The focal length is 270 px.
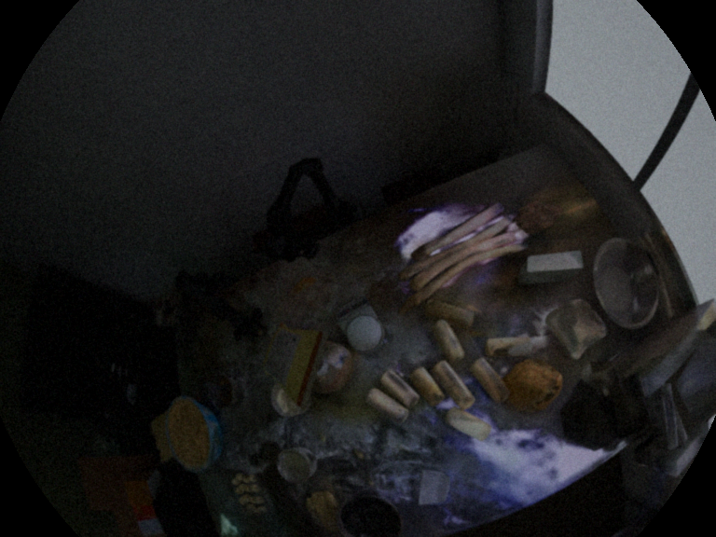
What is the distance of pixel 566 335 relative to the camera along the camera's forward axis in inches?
29.66

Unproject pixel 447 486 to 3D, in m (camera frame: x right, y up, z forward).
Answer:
(0.333, -0.806, 0.716)

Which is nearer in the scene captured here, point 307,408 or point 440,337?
point 440,337

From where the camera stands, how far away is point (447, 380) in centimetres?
83.8

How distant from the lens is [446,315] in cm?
92.2

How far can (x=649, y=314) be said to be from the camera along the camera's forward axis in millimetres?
578

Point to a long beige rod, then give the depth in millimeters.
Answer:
(461, 266), 997 millimeters

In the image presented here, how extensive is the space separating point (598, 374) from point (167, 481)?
2.411 m

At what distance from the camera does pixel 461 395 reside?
80.0 centimetres

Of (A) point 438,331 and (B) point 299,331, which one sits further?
(B) point 299,331

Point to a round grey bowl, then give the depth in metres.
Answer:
(633, 286), 0.707 metres

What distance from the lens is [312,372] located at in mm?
838

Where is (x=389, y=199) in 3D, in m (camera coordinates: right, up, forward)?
(0.179, 0.397, 1.484)

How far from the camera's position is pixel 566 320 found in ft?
2.533

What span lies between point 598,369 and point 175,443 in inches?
78.18

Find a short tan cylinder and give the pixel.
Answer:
(422, 378)

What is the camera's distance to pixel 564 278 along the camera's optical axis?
2.712 ft

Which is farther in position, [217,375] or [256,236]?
[256,236]

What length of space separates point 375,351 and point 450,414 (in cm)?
38.0

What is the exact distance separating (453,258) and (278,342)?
788 mm
